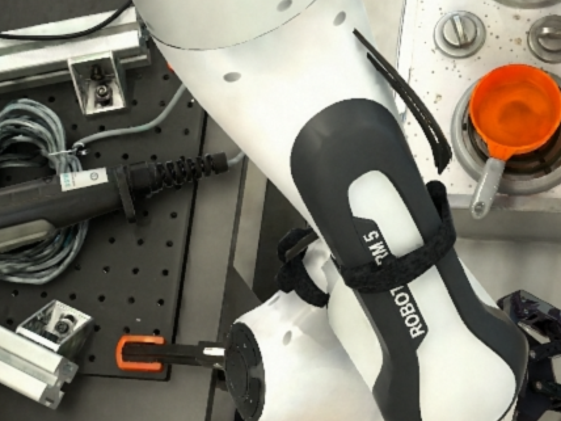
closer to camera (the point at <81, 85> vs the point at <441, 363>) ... The point at <441, 363>
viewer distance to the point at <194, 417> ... 0.93 m
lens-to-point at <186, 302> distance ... 0.96 m
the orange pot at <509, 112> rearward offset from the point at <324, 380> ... 0.36 m
